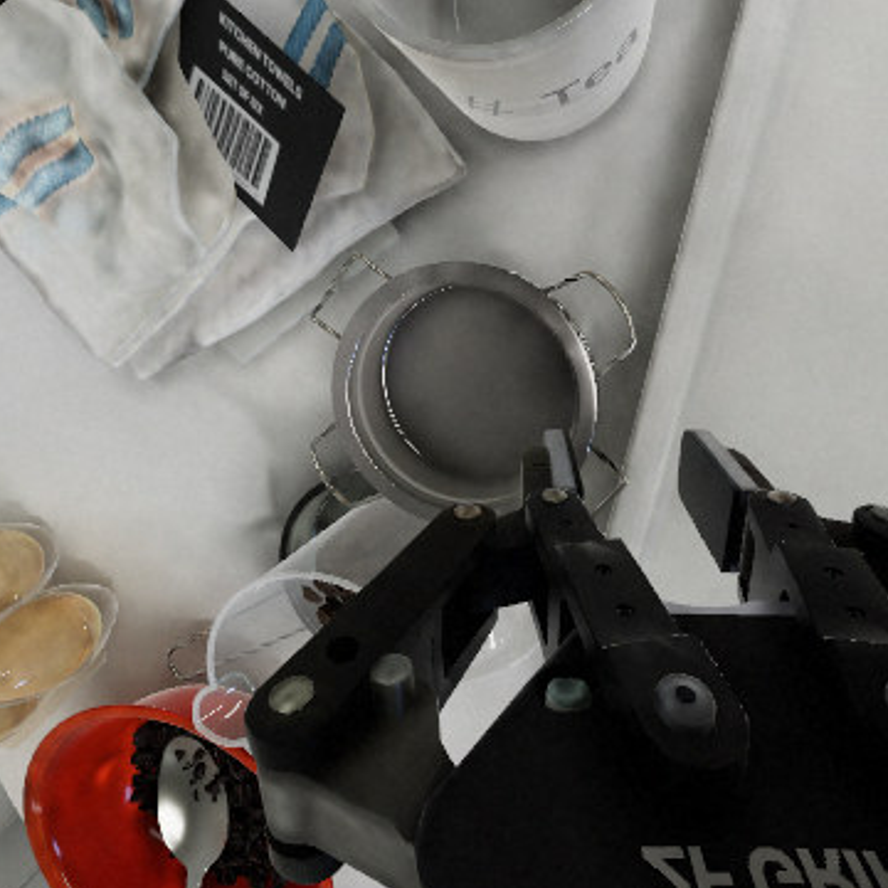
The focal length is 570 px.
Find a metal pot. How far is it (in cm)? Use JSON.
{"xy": [452, 378], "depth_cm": 23.2}
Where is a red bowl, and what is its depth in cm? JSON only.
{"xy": [102, 854], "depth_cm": 29.7}
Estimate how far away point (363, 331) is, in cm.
20.4
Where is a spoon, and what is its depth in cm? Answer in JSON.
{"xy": [205, 842], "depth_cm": 29.3}
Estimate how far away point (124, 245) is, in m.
0.198
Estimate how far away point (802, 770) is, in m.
0.065
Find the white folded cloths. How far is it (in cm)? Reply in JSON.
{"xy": [6, 122], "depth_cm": 19.6}
